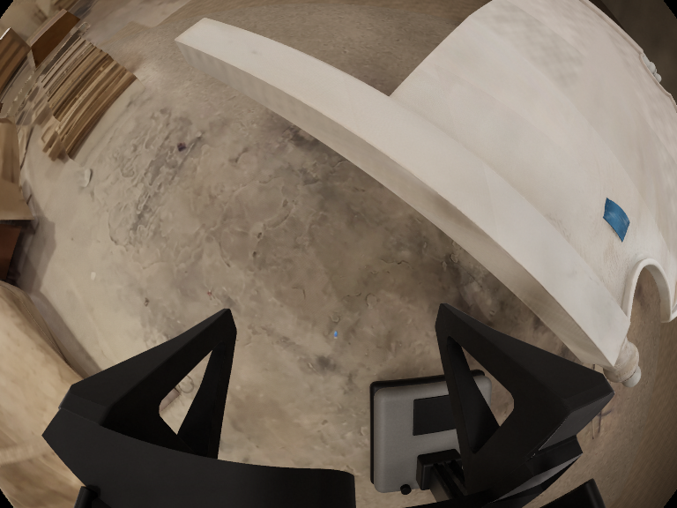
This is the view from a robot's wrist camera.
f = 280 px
(1) Taking depth into account, what's the distance between pixel x=48, y=358 and the blue folded sheet at x=622, y=225? Measure in centimeters. Number only.
Solution: 205.1
(2) distance camera the blue folded sheet at x=622, y=225
Measure in centimeters. Number only.
Solution: 34.2
(3) At what distance from the camera does pixel x=48, y=358 appear? Measure in centimeters. Number only.
Solution: 78.3
(4) Roughly how far is pixel x=498, y=105 from pixel x=551, y=90 in the actual scene? Measure in centimeters. Number only.
Solution: 19.0
(5) whether pixel x=222, y=163 is farther from the viewer than pixel x=637, y=154
True or false?
Solution: True.
